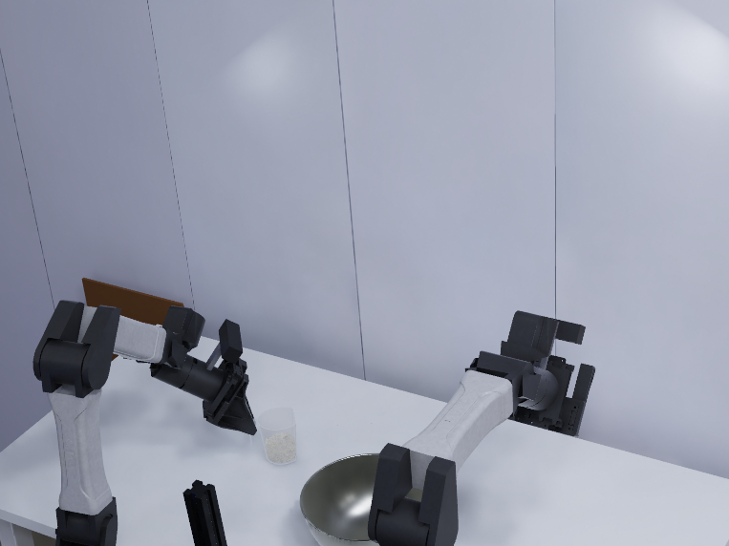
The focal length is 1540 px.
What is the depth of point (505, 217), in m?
2.51
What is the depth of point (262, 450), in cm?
262.7
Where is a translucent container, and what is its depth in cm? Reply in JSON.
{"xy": [279, 451], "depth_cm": 256.8}
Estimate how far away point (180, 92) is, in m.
2.77
